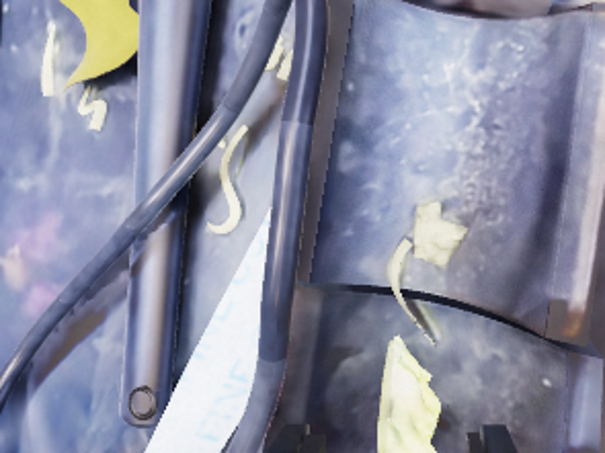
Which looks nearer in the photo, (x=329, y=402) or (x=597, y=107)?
(x=597, y=107)

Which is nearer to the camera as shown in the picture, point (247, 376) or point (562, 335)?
point (562, 335)

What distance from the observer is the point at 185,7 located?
0.133 metres

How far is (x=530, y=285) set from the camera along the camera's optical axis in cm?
7.5

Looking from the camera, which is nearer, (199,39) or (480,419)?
(480,419)

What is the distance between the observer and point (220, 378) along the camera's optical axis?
147mm

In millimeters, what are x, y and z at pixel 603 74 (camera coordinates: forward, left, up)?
(63, -52, 26)

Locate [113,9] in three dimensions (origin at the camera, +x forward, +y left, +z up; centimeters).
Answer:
(15.6, 5.6, 7.1)

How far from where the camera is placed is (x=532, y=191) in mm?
75

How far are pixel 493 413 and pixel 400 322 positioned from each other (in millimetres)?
26

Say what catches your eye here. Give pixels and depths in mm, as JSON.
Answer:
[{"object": "blue-grey curved channel", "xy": [413, 80], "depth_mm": 85}, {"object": "black power cord", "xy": [275, 328], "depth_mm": 82}]

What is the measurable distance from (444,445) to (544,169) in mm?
63

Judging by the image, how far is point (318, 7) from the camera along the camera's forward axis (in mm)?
70

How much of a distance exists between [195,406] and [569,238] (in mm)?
119

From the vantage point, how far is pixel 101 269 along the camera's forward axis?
0.506 feet

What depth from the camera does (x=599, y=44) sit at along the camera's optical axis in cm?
6.3

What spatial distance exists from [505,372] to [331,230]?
4.6cm

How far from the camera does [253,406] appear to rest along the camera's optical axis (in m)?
0.092
